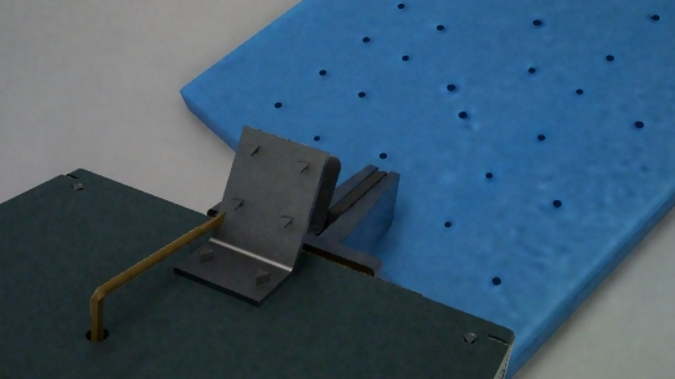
[request] How far is the point at x=439, y=39 from me, looking through this camera?
A. 10 cm
B. 72 cm
C. 19 cm
D. 37 cm
[reply] D. 37 cm
[request] quick q: the point at x=442, y=114 farther from cam than the point at x=161, y=316?
A. Yes
B. No
[reply] A. Yes
[request] Could you tell me how far apart the point at x=661, y=47 and the point at x=161, y=316 really are?
A. 55 cm
B. 26 cm
[reply] B. 26 cm
[request] Check whether the distance from the camera to the point at x=661, y=47 exceeds 20 cm.
A. Yes
B. No
[reply] A. Yes
